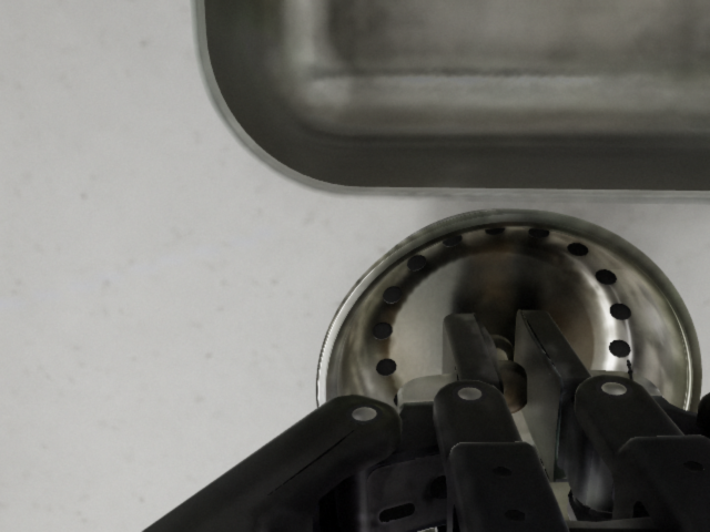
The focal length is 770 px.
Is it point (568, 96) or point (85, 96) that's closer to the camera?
point (85, 96)
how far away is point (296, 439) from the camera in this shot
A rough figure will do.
~5 inches
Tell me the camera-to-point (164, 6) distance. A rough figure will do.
~8 inches
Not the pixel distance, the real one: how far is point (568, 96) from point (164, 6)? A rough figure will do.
~8 inches
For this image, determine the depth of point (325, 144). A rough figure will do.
~13 inches
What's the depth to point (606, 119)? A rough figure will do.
~14 inches
